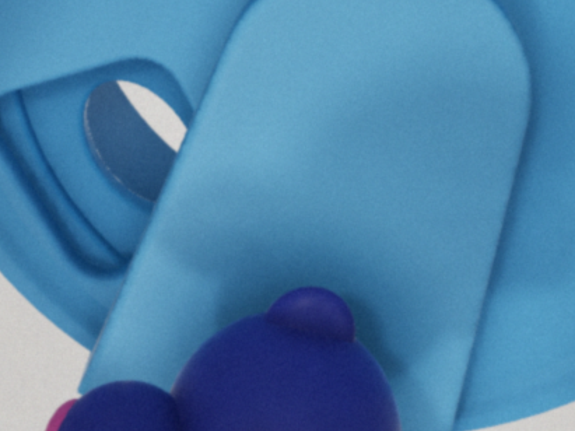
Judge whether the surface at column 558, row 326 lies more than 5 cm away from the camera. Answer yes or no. yes
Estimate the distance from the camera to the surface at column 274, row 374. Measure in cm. Depth: 7.9 cm.
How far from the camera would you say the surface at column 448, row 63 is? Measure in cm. Somewhere near 7.9 cm.
